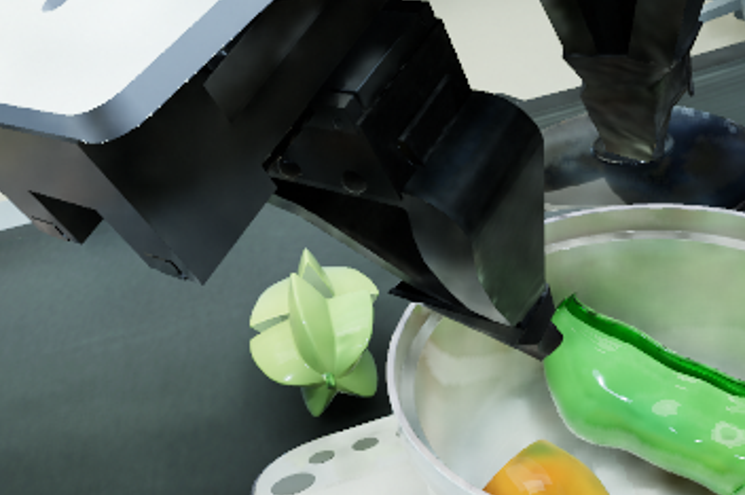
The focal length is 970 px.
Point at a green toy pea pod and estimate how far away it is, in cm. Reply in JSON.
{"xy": [640, 419], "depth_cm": 24.6}
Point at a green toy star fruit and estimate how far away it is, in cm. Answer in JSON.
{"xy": [322, 358], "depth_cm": 33.0}
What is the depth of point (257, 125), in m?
0.11
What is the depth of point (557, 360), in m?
0.27
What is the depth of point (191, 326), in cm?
41.9
